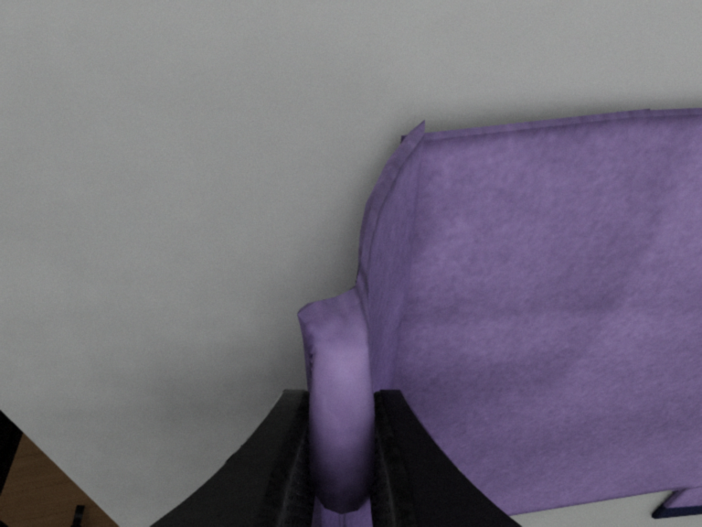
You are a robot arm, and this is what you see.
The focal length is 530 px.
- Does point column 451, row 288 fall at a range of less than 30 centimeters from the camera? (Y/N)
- Y.
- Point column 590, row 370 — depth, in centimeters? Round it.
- 25 centimeters.
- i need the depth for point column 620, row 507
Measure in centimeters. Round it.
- 39 centimeters.
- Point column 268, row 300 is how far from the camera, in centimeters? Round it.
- 20 centimeters.
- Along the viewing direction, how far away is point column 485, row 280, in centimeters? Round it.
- 19 centimeters.
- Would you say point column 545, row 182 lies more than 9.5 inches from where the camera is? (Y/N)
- N.
